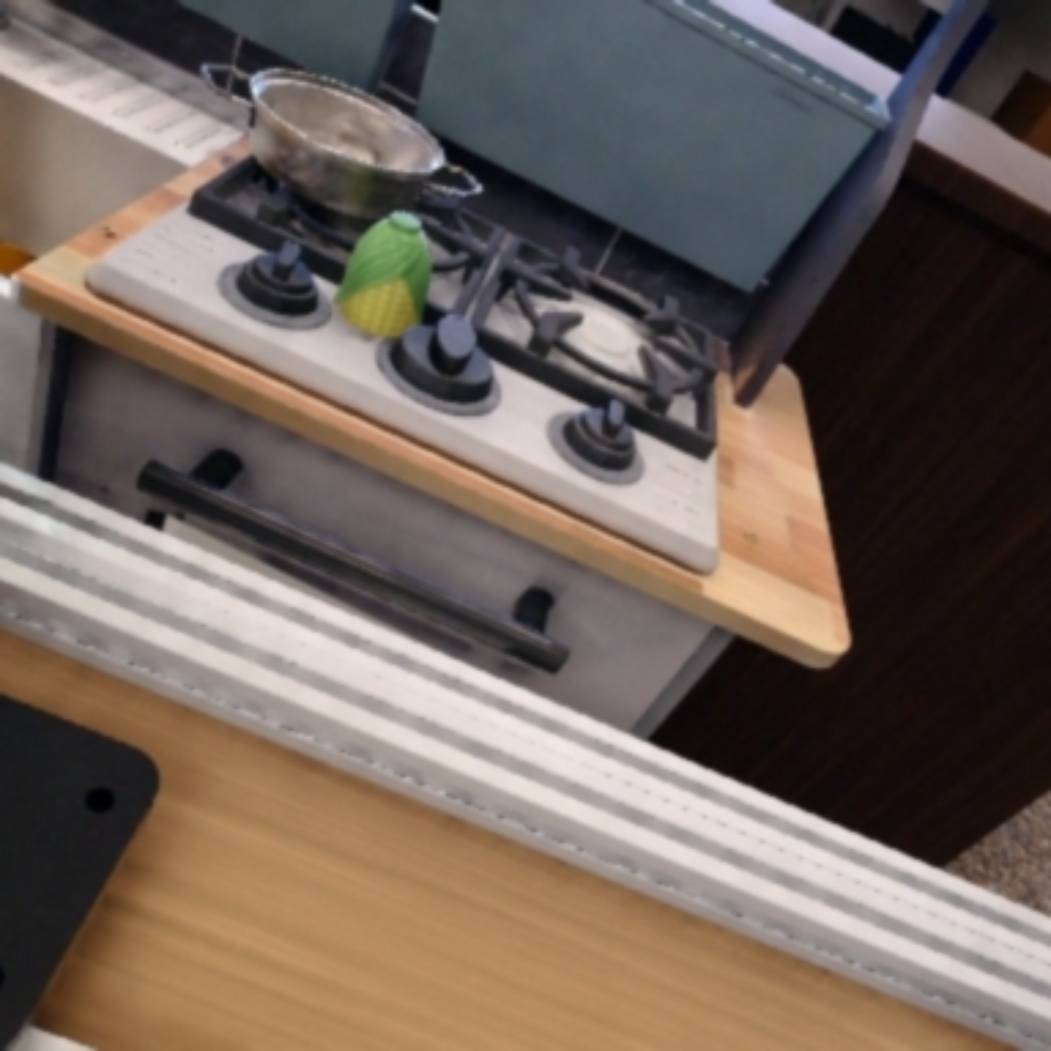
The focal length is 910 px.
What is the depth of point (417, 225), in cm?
39.0
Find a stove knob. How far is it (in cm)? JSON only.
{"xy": [598, 444], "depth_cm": 40.3}
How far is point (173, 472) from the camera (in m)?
0.399
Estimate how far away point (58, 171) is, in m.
0.498
